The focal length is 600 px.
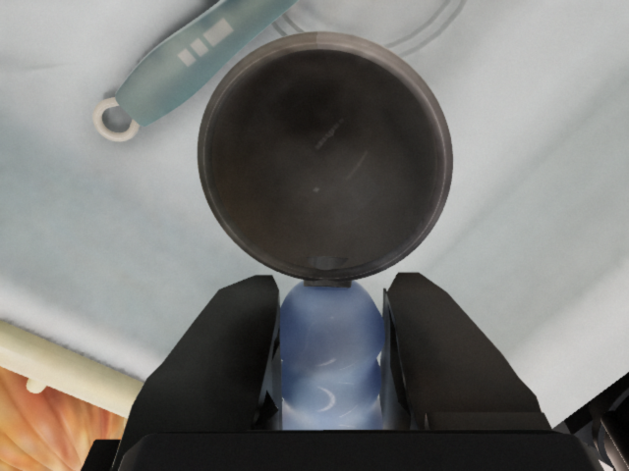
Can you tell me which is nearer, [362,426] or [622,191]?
[362,426]

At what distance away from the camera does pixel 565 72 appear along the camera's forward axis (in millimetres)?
179

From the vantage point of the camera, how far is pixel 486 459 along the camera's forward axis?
33mm

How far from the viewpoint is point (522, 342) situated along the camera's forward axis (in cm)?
16.1

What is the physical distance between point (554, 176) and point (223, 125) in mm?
121

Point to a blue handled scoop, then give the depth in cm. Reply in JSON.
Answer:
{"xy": [362, 141], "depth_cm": 10.3}

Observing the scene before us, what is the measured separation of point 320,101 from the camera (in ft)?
0.33

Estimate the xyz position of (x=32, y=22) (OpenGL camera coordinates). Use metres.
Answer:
(-0.075, 0.057, -0.160)

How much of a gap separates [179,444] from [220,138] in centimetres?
6.4

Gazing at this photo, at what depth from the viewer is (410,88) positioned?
0.268 feet

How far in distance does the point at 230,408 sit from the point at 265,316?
2.2cm

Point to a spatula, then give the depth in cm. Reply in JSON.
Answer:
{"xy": [193, 70], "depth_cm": 15.9}

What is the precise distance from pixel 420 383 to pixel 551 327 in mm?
94

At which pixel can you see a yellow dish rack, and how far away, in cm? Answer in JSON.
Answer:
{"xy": [59, 364], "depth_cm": 13.7}

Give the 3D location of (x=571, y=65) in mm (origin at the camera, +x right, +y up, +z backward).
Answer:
(76, 50, -178)

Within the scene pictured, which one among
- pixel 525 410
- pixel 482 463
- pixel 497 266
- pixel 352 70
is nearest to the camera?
pixel 482 463

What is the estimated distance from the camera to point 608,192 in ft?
0.53

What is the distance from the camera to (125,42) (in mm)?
165

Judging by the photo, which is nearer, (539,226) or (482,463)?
(482,463)

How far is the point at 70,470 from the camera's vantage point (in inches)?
6.28
